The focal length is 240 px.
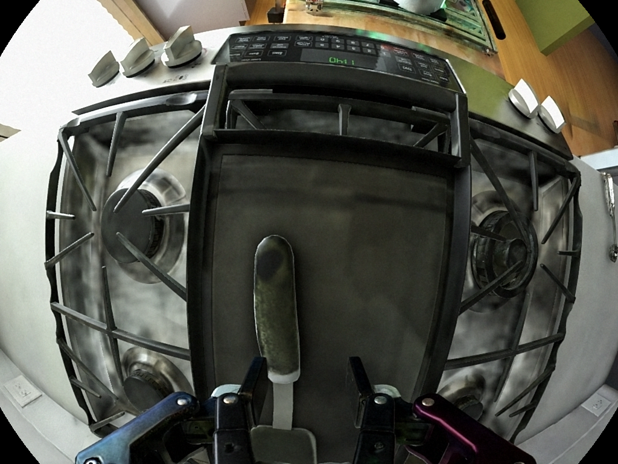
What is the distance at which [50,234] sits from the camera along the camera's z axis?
20.1cm

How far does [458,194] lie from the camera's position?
0.576ft

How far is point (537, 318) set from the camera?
0.840ft

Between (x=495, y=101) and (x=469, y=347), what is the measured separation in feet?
1.112

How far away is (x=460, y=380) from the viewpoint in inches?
10.88

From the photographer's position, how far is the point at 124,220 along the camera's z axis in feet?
0.748

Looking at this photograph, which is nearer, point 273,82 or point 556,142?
point 273,82

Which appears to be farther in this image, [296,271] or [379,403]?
[296,271]

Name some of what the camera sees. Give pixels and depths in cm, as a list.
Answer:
- range knob (103, 76): 19.7 cm
- spatula (278, 287): 16.1 cm

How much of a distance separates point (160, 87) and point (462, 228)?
0.324 meters

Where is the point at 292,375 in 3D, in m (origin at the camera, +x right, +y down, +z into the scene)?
(-0.013, 0.108, 0.163)

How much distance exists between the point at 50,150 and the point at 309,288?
486 mm

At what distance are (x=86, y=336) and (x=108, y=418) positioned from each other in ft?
0.440

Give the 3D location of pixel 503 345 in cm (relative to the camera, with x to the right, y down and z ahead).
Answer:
(31.4, 18.4, 27.8)

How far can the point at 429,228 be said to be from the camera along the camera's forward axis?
17.9cm

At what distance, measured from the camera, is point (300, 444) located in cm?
17.0

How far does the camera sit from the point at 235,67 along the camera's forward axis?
16.1cm

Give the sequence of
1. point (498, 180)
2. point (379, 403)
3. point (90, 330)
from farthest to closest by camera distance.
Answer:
point (90, 330) > point (498, 180) > point (379, 403)
